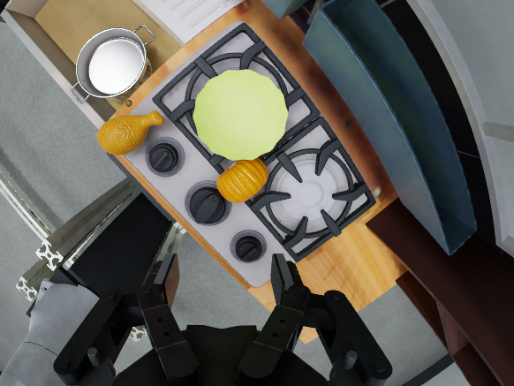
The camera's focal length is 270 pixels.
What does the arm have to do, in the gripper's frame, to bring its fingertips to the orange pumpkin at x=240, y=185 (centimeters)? My fingers reach the orange pumpkin at x=240, y=185 once I move 1.5 cm to the right, 1.6 cm up and 14.1 cm forward.
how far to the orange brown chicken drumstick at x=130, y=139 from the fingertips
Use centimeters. The Euclidean distance from the gripper fingertips to the orange brown chicken drumstick at x=130, y=139 is 19.6 cm.
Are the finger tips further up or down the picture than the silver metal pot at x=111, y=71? The finger tips are further down in the picture.
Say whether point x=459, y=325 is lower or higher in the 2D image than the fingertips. Point x=459, y=325 is lower in the 2D image.
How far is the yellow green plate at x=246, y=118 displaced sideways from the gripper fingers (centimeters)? To line the gripper up with the yellow green plate at x=246, y=118, it needs to move 2.2 cm to the right.
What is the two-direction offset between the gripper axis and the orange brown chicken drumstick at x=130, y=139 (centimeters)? The alignment correction needed for the orange brown chicken drumstick at x=130, y=139 in gripper coordinates is 11.0 cm to the left and 7.4 cm up.
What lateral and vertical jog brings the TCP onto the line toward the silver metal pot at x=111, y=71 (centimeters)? To face the silver metal pot at x=111, y=71 head-on, the hand should translate 17.4 cm to the left and 17.5 cm up.
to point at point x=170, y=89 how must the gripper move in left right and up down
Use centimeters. Relative to where the gripper currently aims, point x=170, y=89 lies 6.9 cm to the left and 13.0 cm up.
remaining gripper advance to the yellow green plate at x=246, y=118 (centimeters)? Only counting the approach direction, the yellow green plate at x=246, y=118 is forward of the fingertip plane by 16.1 cm.
